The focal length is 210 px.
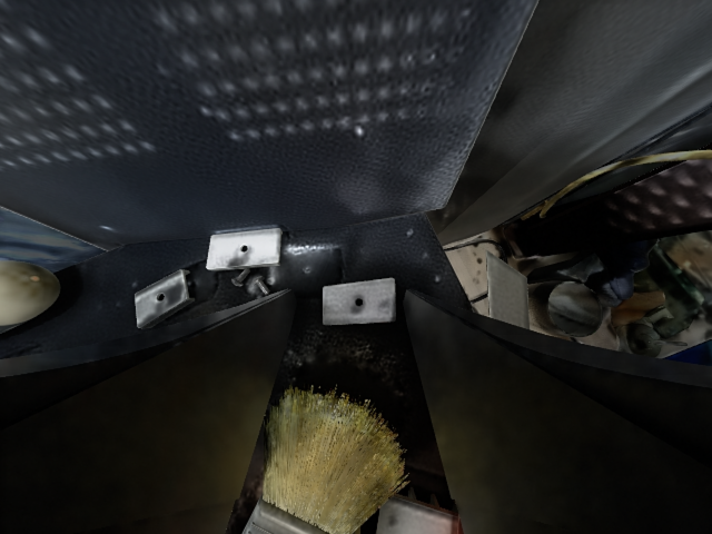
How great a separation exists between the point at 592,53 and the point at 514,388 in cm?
15.8

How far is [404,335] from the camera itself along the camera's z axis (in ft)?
0.35

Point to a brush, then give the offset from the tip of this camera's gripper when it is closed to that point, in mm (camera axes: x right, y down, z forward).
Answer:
(335, 477), offset (-5, 65, -27)

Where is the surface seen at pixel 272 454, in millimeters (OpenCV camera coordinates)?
(-32, 72, 80)

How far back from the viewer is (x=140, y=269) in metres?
0.12

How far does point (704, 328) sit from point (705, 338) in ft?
0.07

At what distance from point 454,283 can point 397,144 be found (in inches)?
2.93

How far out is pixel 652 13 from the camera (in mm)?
84

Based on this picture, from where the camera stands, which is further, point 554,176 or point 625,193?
point 625,193

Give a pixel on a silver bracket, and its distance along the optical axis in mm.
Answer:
(227,244), 110 mm

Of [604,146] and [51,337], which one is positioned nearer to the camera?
[51,337]

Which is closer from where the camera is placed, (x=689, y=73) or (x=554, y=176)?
(x=689, y=73)

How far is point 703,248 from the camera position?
496 millimetres

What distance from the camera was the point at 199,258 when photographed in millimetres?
116

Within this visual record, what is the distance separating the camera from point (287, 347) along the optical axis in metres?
0.11

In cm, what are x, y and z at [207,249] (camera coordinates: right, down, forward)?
(-8.3, -1.0, 11.7)

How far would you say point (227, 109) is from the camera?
6.2 centimetres

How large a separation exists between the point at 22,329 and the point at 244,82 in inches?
6.91

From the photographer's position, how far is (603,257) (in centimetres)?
40.8

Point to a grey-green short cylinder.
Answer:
(645, 339)
